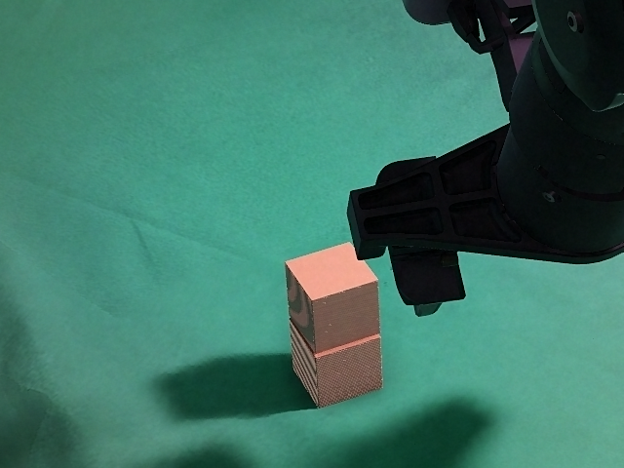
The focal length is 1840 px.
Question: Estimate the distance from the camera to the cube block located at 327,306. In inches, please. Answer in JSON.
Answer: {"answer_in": 30.3}

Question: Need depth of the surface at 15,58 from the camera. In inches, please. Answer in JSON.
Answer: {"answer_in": 41.1}

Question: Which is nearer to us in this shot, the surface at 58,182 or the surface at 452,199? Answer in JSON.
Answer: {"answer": "surface at 452,199"}

